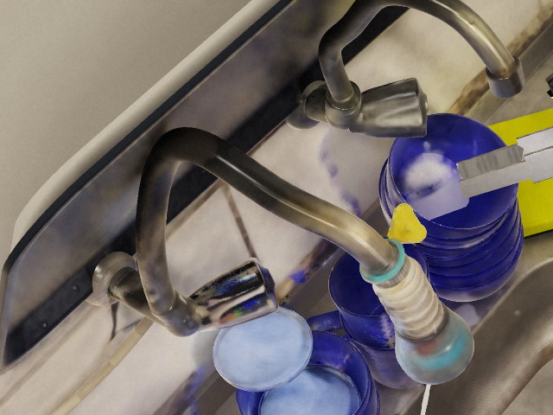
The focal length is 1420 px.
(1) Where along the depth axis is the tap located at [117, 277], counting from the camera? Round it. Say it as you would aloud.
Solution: ninety-nine centimetres
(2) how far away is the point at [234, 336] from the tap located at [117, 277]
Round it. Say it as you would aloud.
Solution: nineteen centimetres
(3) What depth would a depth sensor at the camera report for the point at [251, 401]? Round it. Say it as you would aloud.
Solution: one hundred fifteen centimetres
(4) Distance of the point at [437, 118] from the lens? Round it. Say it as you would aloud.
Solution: one hundred fifteen centimetres
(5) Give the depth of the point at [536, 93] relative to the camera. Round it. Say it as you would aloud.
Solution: one hundred thirty-three centimetres
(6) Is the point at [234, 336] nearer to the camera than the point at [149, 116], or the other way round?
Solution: the point at [149, 116]
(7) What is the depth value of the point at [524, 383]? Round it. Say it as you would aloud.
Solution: one hundred thirty centimetres
